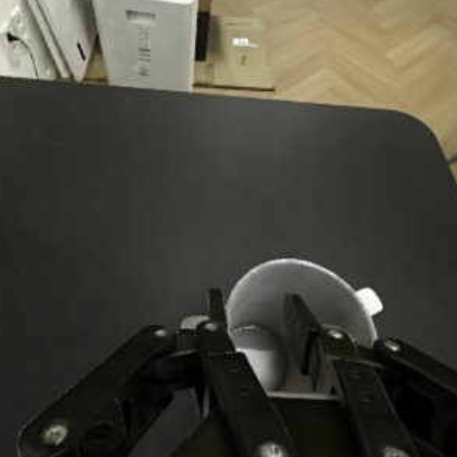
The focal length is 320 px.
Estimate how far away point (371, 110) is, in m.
0.463
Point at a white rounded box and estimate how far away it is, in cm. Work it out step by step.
Location: (158, 6)
Endpoints: (96, 21), (196, 28)
Size in pixels = √((196 - 96)² + (28 - 21)²) = 100 px
Real size ≈ 35.3 cm
Distance from the camera = focal length · real size / size in pixels = 320 · 35.3 / 100 = 113.0 cm
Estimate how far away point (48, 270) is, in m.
0.311
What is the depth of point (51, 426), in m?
0.072
